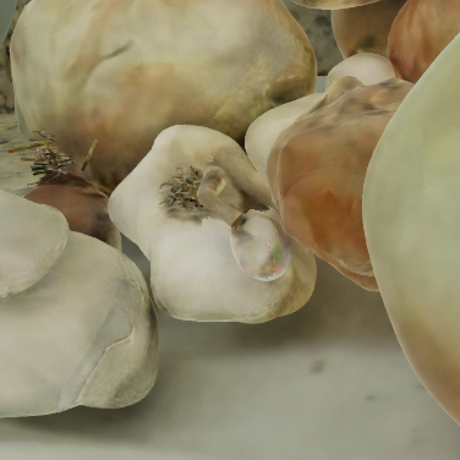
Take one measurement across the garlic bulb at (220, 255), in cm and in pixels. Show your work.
Physical size ≈ 5.1 cm
Endpoints: (151, 150), (263, 321)
Size in pixels = √((263 - 151)² + (321 - 150)²) = 204 px
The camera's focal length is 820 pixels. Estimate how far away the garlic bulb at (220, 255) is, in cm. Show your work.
Depth = focal length · physical size / size in pixels = 820 · 5.1 / 204 = 20.5 cm
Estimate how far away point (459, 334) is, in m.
0.11
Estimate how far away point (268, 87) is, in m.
0.24
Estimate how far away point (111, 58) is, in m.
0.22
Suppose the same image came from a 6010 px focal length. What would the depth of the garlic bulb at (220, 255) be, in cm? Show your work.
Depth = focal length · physical size / size in pixels = 6010 · 5.1 / 204 = 150.2 cm
